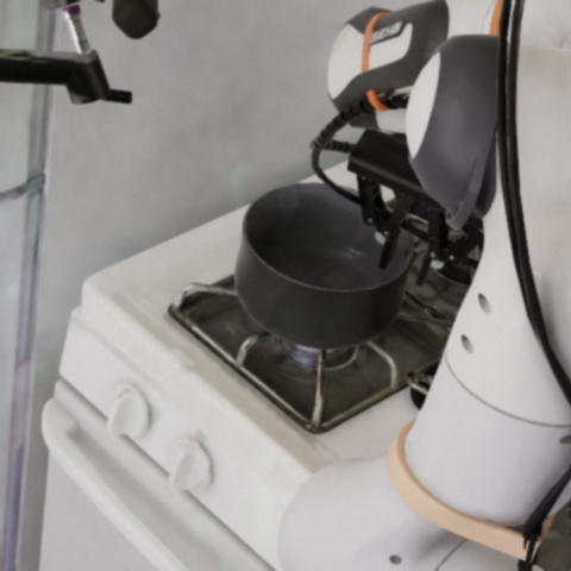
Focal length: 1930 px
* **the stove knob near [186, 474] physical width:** 0.04 meters
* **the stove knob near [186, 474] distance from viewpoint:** 1.83 meters
